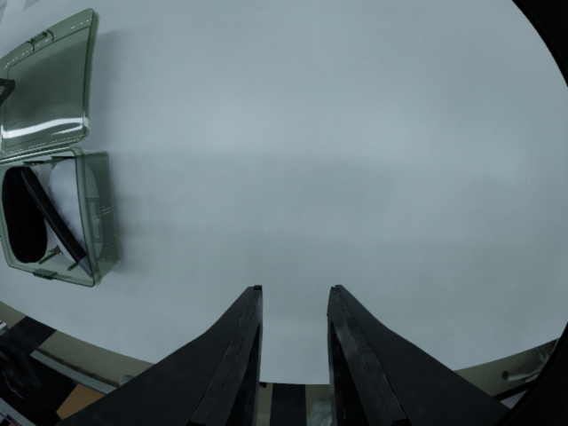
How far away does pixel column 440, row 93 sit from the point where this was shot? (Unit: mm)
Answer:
185
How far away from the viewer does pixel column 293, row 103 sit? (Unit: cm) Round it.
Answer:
19
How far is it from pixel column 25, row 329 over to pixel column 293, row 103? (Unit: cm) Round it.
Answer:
72
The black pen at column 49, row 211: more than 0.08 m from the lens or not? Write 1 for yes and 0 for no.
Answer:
1
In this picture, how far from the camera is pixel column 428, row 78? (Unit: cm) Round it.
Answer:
18
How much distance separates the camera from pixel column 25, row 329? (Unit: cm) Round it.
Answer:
36
